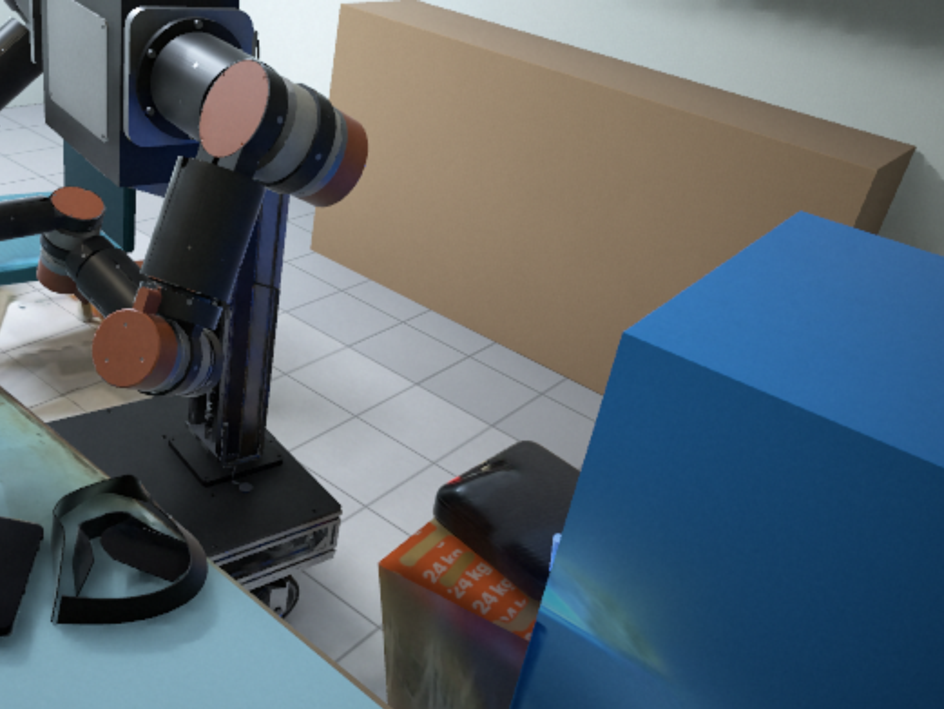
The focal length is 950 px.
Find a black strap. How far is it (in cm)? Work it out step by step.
Position in the image: (133, 543)
Opposite edges: (50, 550), (202, 550)
Size in pixels = 202 − 50 = 152 px
Actual size ≈ 15.5 cm
Distance = focal length × actual size / size in pixels = 950 × 15.5 / 152 = 96.9 cm
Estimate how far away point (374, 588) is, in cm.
224.9
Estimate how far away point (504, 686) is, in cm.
165.1
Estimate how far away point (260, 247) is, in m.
1.742
